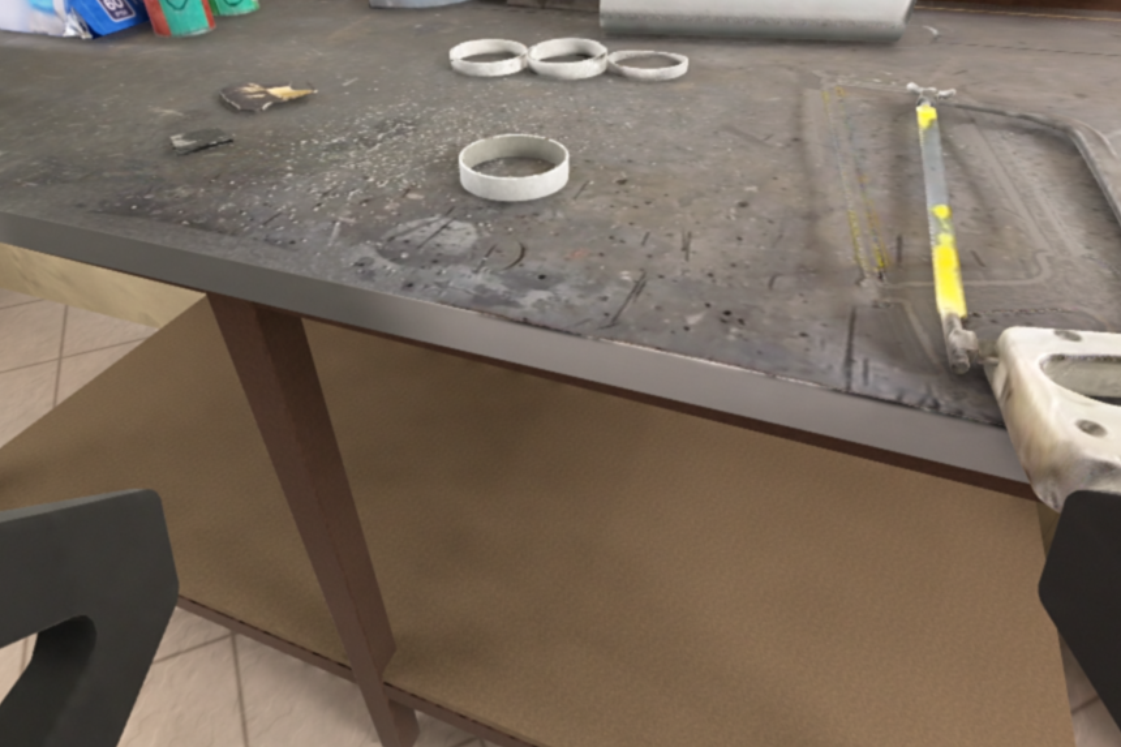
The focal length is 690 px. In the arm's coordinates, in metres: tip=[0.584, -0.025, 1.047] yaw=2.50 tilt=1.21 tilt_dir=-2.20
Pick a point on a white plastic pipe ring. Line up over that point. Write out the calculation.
White plastic pipe ring: at (546, 181)
Where the gripper would land: below the image
Offset right in the image ~ 0.002 m
Offset up in the image ~ 0.385 m
Image right, in the arm's axes = (cos(yaw), sin(yaw)) = (cos(2.50), sin(2.50)) = (-0.801, 0.598)
Image up, in the arm's axes = (-sin(yaw), cos(yaw)) = (-0.598, -0.801)
Move = offset right * image right + offset up * image up = 0.002 * (-0.801, 0.598) + 0.385 * (-0.598, -0.801) = (-0.232, -0.307) m
New position = tip + move = (0.584, -0.025) + (-0.232, -0.307) = (0.352, -0.332) m
Distance to move = sqrt((-0.232)**2 + (-0.307)**2) = 0.385 m
Lined up already (within 0.02 m)? 0.385 >= 0.02, so no
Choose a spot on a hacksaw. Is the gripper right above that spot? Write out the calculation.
Hacksaw: at (1044, 376)
Where the gripper would land: below the image
Offset right in the image ~ 0.195 m
Offset up in the image ~ 0.164 m
Image right, in the arm's axes = (cos(yaw), sin(yaw)) = (cos(2.50), sin(2.50)) = (-0.801, 0.598)
Image up, in the arm's axes = (-sin(yaw), cos(yaw)) = (-0.598, -0.801)
Move = offset right * image right + offset up * image up = 0.195 * (-0.801, 0.598) + 0.164 * (-0.598, -0.801) = (-0.254, -0.015) m
New position = tip + move = (0.584, -0.025) + (-0.254, -0.015) = (0.330, -0.040) m
Distance to move = sqrt((-0.254)**2 + (-0.015)**2) = 0.254 m
Lined up (within 0.02 m)? 0.254 >= 0.02, so no
